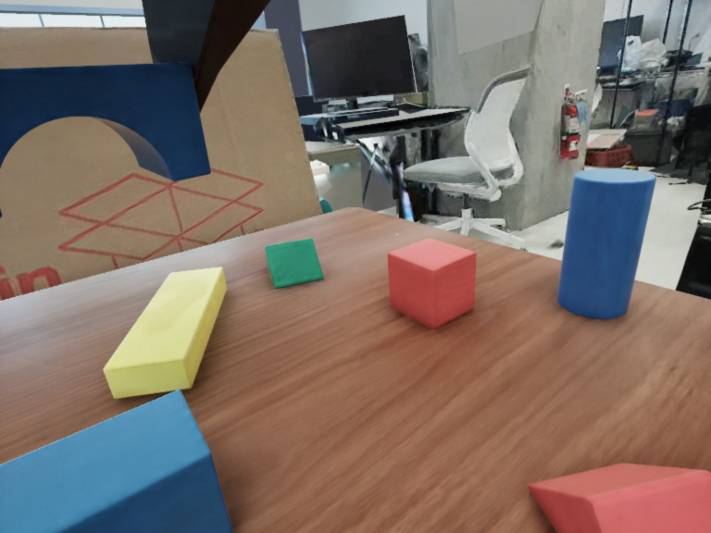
- camera range to the green triangular block @ <294, 263> (centimeters): 24.3
- camera range to the yellow flat block @ <180, 300> (centimeters): 19.8
- depth of the blue cylinder @ <597, 283> (centimeters): 17.6
- depth order the blue arch block @ <169, 131> vs the red cube @ <435, 282> - farther: red cube
- the white chair @ <480, 162> camera range (centimeters): 190.1
- farthest of the spot at <668, 421> and the spot at <98, 409>: spot at <98, 409>
- further back: the spot at <138, 242> or the spot at <645, 469>: spot at <138, 242>
